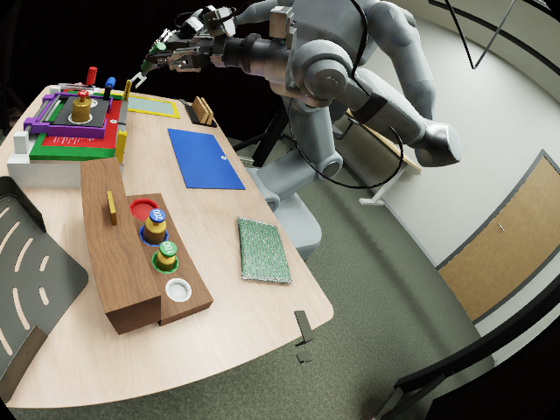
Looking at this photo, is the slotted corner shelf tray near column 69, row 279 or the blue panel near column 199, row 160 farther from where the picture was taken?
The blue panel.
Which one is farther, camera-wise: the case near column 167, row 296 or the surface at column 440, row 401?
The surface at column 440, row 401.
Do you think the surface at column 305, row 228 or the tester near column 62, row 167 is closer to the camera?
The tester near column 62, row 167.
Of the two, the surface at column 311, row 55 and the surface at column 206, row 10, which is closest to the camera?
The surface at column 311, row 55.
what is distance of the yellow bordered panel near column 160, row 107 to the camera
Round it. Say it as you would aloud.
Sixty centimetres.
